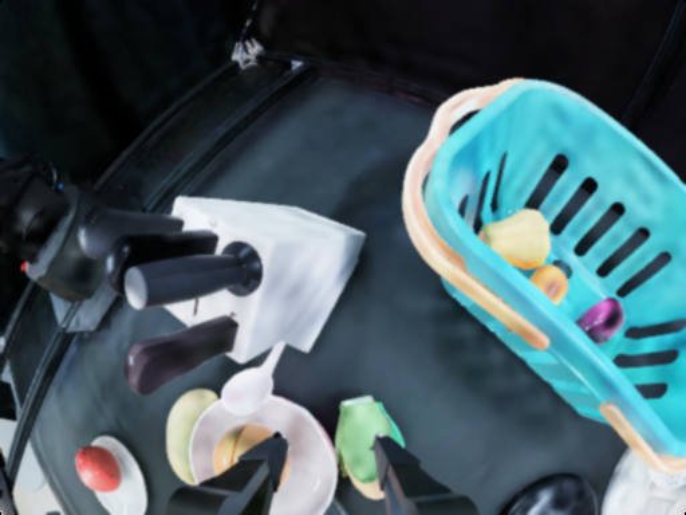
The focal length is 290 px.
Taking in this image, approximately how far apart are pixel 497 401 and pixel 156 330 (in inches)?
12.61

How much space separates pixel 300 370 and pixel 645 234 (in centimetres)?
41.9

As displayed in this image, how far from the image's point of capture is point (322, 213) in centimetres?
28.2

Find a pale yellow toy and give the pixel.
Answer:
[180,437]

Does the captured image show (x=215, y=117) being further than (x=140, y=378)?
Yes

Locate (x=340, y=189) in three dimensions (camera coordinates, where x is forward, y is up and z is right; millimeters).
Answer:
(292, 68, -2)

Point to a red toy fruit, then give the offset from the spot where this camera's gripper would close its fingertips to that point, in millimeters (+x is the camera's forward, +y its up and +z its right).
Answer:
(105, 471), offset (21, -99, -212)

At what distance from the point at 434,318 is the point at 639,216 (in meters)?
0.200

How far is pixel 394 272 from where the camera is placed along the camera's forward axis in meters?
0.248

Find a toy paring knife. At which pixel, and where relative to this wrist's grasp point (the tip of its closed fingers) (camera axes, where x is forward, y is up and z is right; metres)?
(219, 334), offset (-0.021, 0.066, -0.045)

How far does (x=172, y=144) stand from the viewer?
0.378m

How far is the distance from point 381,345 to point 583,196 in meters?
0.286

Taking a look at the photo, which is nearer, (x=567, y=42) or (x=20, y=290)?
(x=567, y=42)

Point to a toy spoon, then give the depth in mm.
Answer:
(255,384), 155 mm

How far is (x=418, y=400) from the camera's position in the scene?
202 mm

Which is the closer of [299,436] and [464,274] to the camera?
[464,274]

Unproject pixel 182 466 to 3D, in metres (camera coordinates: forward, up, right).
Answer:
(0.167, -0.164, -0.126)

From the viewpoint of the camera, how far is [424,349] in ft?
0.716

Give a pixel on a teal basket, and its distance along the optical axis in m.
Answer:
(621,169), 0.146 m

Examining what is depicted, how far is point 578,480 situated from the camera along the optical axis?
0.449 ft

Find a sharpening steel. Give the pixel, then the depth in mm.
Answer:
(193, 274), 87 mm

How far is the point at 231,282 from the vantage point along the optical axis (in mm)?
107

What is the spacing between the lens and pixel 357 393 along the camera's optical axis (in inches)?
8.27
